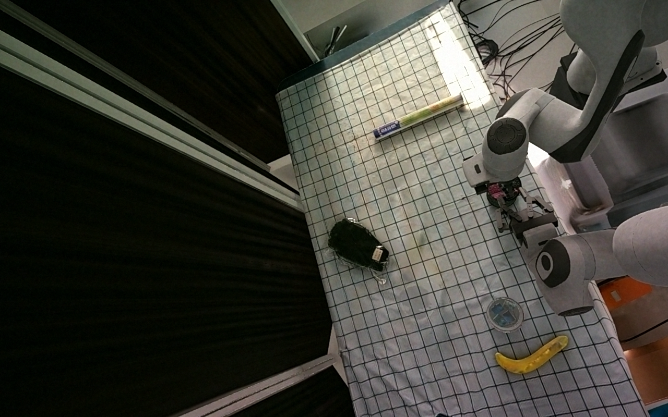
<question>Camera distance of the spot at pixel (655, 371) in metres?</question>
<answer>Looks like 1.36 m.</answer>
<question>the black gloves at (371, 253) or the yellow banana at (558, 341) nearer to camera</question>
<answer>The yellow banana is in front.</answer>
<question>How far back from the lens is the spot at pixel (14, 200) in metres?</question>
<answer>0.57 m, roughly.</answer>
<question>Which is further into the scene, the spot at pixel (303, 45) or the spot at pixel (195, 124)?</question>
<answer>The spot at pixel (195, 124) is more distant.</answer>
